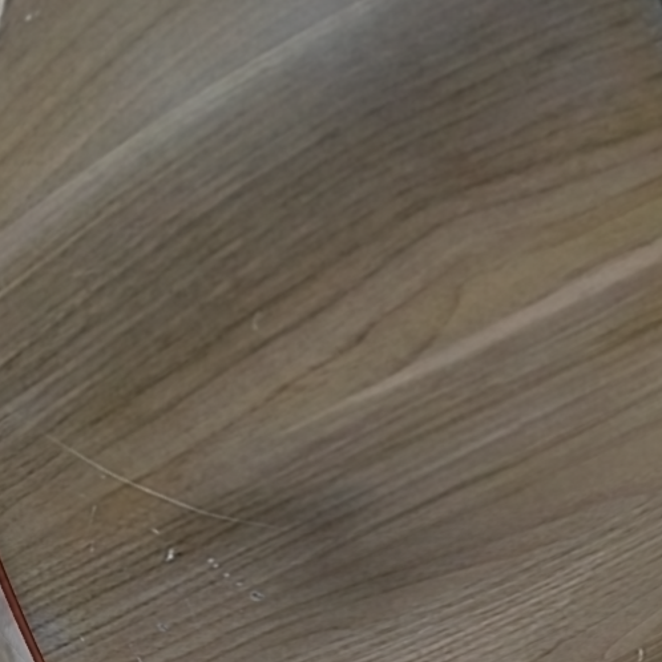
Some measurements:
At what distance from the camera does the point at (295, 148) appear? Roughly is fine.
around 8 inches
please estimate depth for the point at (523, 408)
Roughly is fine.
around 9 inches
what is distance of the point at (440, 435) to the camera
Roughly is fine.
around 9 inches
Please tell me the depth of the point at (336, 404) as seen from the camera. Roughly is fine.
around 9 inches
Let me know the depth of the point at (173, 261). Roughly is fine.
around 8 inches
